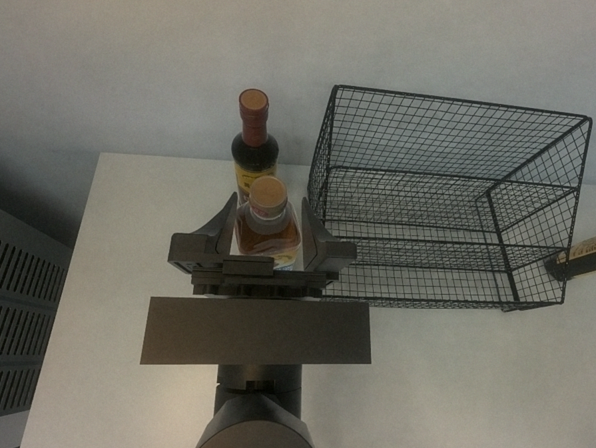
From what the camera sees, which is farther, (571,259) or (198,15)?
(571,259)

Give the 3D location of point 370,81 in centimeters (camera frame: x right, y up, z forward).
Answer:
(10.1, 19.5, 42.1)

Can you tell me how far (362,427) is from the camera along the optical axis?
1.404 ft

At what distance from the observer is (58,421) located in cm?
39.8

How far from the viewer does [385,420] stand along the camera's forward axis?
435 mm

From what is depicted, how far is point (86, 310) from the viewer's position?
1.495ft

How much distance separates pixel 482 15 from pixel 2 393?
0.968 meters

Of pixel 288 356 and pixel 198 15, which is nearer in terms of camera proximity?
pixel 288 356

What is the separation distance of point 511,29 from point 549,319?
1.587ft

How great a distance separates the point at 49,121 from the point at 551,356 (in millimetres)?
913

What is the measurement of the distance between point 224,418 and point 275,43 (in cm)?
38.7

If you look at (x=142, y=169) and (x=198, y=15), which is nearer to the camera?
(x=198, y=15)

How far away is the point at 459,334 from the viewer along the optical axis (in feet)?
1.633

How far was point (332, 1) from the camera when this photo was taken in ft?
1.081

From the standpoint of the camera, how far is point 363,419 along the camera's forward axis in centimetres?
43.3

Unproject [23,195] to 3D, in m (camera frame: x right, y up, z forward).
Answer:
(-0.613, 0.061, 0.708)

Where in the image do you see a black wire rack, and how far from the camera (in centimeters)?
(515, 294), 49.1 centimeters

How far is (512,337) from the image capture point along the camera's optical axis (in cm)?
50.5
